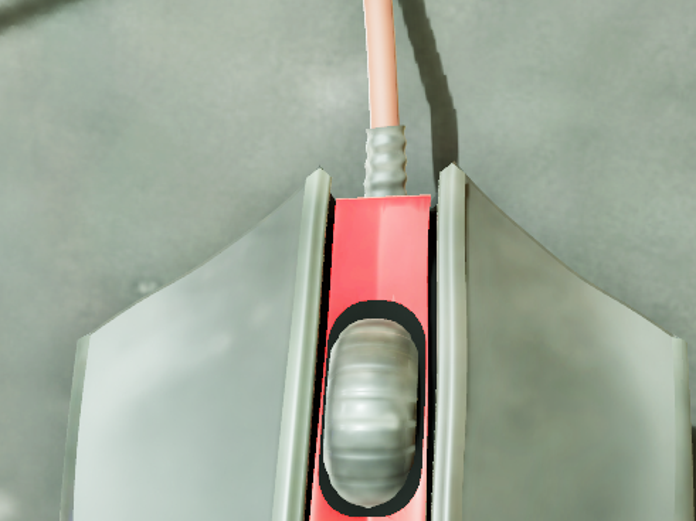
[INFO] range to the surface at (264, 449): 9.4 centimeters
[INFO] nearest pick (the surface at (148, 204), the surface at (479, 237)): The surface at (479, 237)
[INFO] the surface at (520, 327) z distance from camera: 9.9 centimeters
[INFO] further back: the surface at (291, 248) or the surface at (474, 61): The surface at (474, 61)
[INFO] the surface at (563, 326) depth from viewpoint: 10.0 centimeters
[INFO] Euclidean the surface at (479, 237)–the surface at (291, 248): 2.1 centimeters
